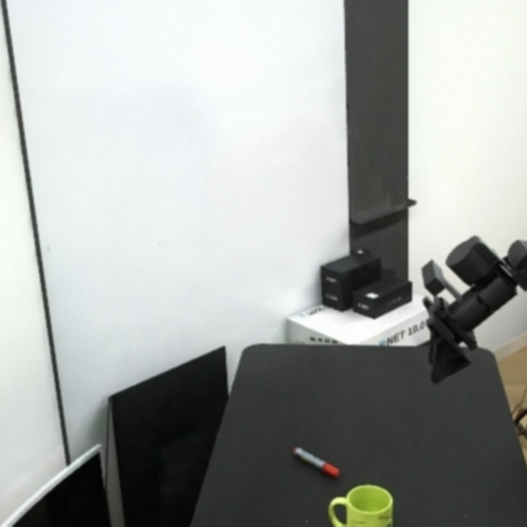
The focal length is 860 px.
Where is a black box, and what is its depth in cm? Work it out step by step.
Pixel: (372, 302)
Edges: (352, 310), (411, 284)
Size in the image = √((411 − 352)² + (310 − 284)²) = 64 px
True size ≈ 22.9 cm
Distance from the camera = focal length × true size ÷ size in the image = 860 × 22.9 ÷ 64 = 307.7 cm
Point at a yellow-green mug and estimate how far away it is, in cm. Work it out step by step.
Pixel: (373, 500)
Edges: (329, 506), (392, 506)
Size in the image = 392 − 329 = 63 px
True size ≈ 12.5 cm
Distance from the camera = focal length × true size ÷ size in the image = 860 × 12.5 ÷ 63 = 170.6 cm
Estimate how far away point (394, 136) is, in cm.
309.7
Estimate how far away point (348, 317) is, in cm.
290.1
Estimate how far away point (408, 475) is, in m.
1.849
